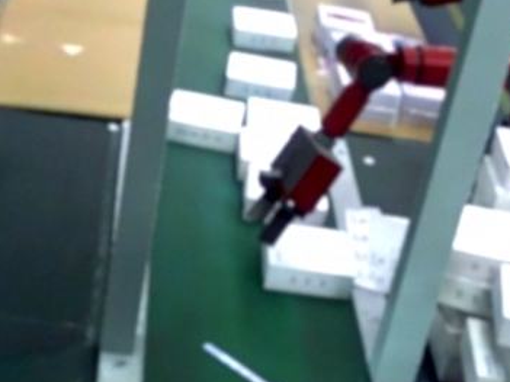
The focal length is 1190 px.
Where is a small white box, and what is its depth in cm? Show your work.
Location: (253, 77)
Edges: (228, 74), (293, 86)
Size in pixels = sqrt((293 - 228)**2 + (86 - 74)**2) = 66 px
Actual size ~ 13.0 cm
Depth = focal length * actual size / size in pixels = 1190 * 13.0 / 66 = 234.4 cm
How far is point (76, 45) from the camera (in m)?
2.39
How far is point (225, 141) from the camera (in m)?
2.12
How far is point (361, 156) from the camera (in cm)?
221.9
